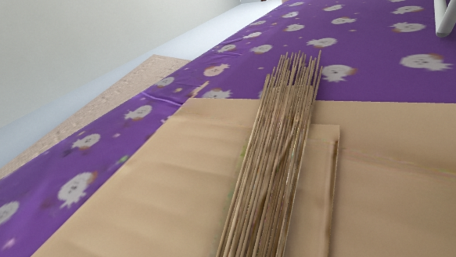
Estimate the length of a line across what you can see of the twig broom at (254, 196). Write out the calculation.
Real size ≈ 4.3 cm
Opposite edges: (234, 190), (292, 207)
Size in pixels = √((292 - 234)² + (207 - 190)²) = 60 px
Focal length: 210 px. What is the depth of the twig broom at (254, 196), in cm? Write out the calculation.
Depth = focal length × real size / size in pixels = 210 × 4.3 / 60 = 15.1 cm
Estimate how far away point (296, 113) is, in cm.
20.8
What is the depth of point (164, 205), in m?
0.17
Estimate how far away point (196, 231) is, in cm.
15.2
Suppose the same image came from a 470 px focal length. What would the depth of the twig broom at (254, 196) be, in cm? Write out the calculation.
Depth = focal length × real size / size in pixels = 470 × 4.3 / 60 = 33.7 cm
